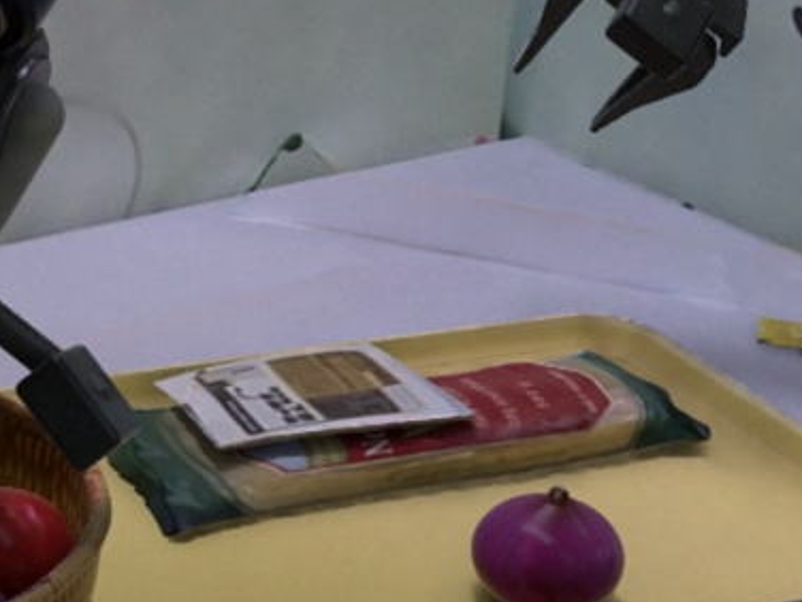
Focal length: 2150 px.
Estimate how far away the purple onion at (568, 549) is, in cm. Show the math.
Real span ≈ 6.7 cm
Edge pixels: (475, 571), (619, 537)
Span in the image = sqrt((619 - 475)^2 + (571 - 537)^2) = 148 px
Depth = focal length * real span / span in the image = 2150 * 6.7 / 148 = 97.3 cm
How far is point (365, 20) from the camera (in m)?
1.45
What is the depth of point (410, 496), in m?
1.07
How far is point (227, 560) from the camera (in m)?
0.99
